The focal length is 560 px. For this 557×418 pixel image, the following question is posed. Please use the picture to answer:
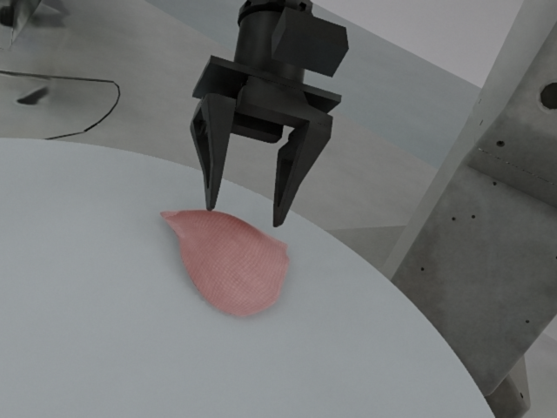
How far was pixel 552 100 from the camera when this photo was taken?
0.565 metres

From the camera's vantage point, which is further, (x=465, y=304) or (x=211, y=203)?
(x=465, y=304)

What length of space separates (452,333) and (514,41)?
14.22 inches

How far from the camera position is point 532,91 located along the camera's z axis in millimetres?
502

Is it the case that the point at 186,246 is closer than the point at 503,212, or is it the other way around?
the point at 186,246

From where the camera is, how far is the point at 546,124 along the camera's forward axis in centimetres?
50.9

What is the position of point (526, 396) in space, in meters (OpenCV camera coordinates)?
(0.418, 0.316, 0.935)

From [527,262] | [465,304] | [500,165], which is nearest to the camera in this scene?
[500,165]

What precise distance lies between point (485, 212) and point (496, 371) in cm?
21.7

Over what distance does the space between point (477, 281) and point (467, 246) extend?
4.8 cm

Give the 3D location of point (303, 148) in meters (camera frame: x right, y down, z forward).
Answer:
(0.018, -0.044, 0.406)

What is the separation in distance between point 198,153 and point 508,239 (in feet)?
1.261

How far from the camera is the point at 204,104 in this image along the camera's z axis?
0.388 m

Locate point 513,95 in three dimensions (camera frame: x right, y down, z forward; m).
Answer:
(0.217, -0.105, 0.513)

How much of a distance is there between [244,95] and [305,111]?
0.155 ft

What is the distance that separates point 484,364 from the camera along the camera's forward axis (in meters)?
0.697

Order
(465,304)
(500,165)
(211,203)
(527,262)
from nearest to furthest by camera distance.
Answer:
(211,203)
(500,165)
(527,262)
(465,304)

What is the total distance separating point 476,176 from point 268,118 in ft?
0.978

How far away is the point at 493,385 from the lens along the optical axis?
0.705 m

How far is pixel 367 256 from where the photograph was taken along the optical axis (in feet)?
3.196

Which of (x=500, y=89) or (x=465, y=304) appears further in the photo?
(x=465, y=304)

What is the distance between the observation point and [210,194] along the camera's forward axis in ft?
1.295

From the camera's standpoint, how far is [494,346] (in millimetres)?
682
